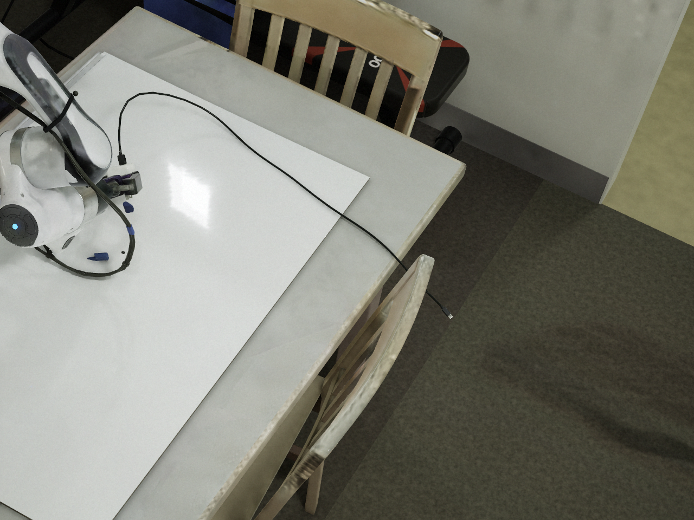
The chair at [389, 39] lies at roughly two hundred forty-eight centimetres from the camera.
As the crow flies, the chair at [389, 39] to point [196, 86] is thirty-nine centimetres.
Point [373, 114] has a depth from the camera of two hundred fifty-six centimetres.
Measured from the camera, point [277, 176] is two hundred thirty-one centimetres away.
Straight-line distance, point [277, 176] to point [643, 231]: one hundred forty-four centimetres.
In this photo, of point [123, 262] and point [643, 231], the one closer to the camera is point [123, 262].
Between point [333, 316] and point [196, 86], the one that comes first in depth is point [333, 316].
